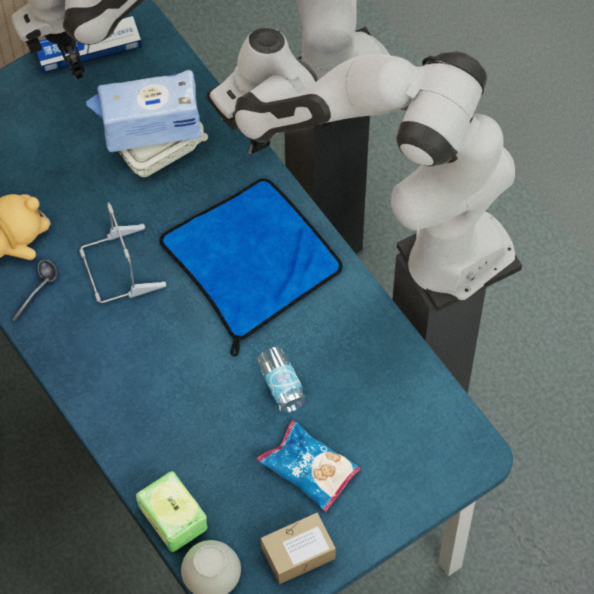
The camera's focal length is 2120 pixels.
Can you tell how far the light blue wipes pack at pixel x=123, y=106 is from the camera? I need it in feet.
=> 14.3 ft
what is distance of the yellow plush toy at pixel x=17, y=224 to the camera
I need it in feet.
=> 14.3 ft
At what distance from the camera does the wire stand at pixel x=158, y=285 appear? I need it in feet.
=> 14.4 ft
How far apart, point to point, are the wire stand at pixel x=158, y=285 and the green tissue pack at pixel x=155, y=503? I need it in feet.
=> 1.7 ft
Out of point x=80, y=510 and the blue snack bag at pixel x=328, y=478, which is closer in?
=> The blue snack bag at pixel x=328, y=478
How far from the camera would you say point x=286, y=518 is? I need it in feet.
=> 13.7 ft
Using depth, how far is the light blue wipes pack at pixel x=123, y=106 from the yellow plush toy at pixel x=17, y=224? I need it in feet.
=> 1.1 ft
How far into the scene is point x=267, y=441, counting from the camera? I need it in feet.
=> 13.9 ft
